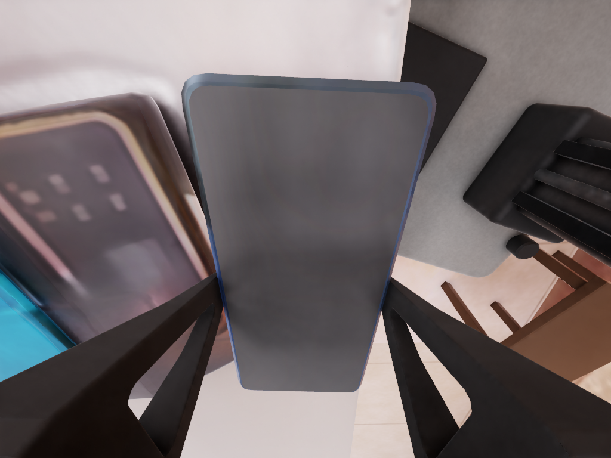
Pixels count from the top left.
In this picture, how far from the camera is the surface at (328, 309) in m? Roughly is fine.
0.11 m.
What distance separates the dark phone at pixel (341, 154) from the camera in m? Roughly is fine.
0.08 m.
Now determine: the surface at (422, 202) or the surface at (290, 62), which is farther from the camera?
The surface at (422, 202).
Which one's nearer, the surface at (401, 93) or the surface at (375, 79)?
The surface at (401, 93).
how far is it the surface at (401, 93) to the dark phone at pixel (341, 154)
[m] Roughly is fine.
0.02 m.
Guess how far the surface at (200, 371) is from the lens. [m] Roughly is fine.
0.09 m.
